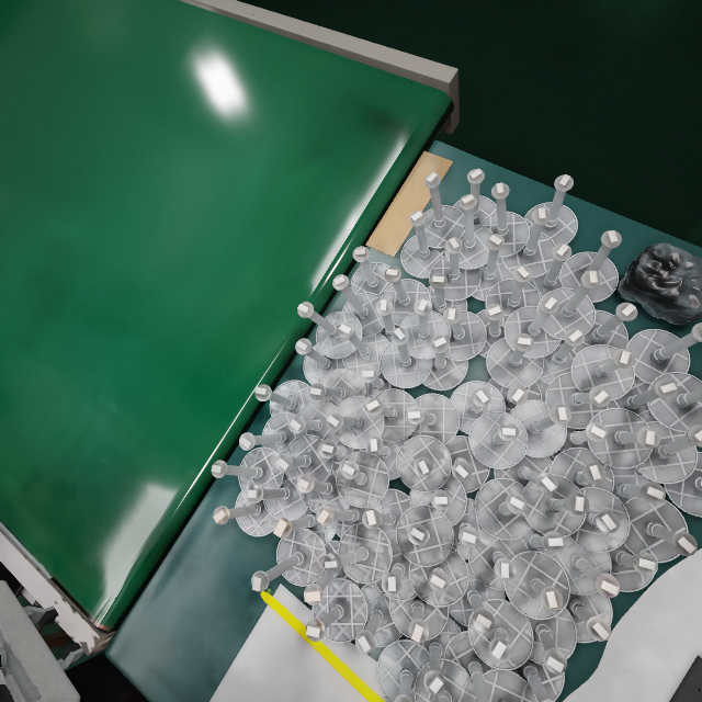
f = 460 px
Q1. Please verify whether the lens is less than 1100 mm from the gray ribbed disc at (453,489).
A1. Yes.

Q2. What's the range from the camera to the point at (75,615)? Answer in mm. Just the number.
A2. 855

Q3. Give me the range from the camera to the point at (444,513). Answer in mm. Just the number.
A3. 770

Q4. What's the distance to the point at (313,226) from the camera position? Answer in mm. Just the number.
A4. 955

